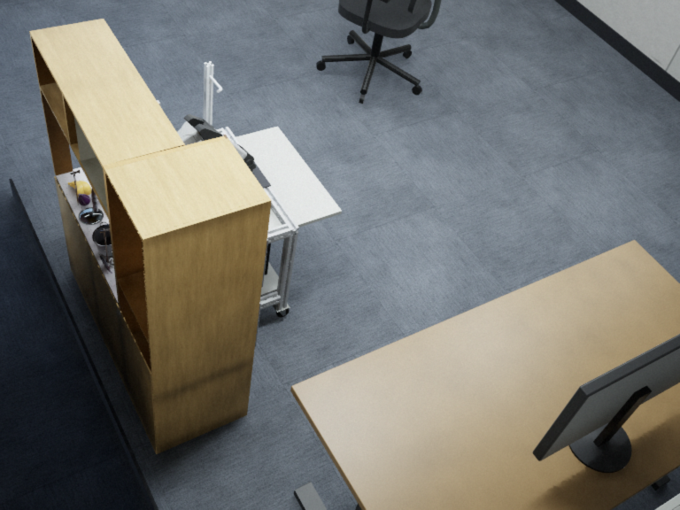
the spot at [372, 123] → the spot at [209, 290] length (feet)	7.5
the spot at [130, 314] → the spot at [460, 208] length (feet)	6.4
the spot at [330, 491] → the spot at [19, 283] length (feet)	5.2
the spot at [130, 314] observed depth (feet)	8.7
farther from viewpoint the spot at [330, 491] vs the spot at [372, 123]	spot at [372, 123]
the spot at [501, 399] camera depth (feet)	7.8
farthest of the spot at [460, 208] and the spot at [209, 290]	spot at [460, 208]
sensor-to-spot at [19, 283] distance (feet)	10.7
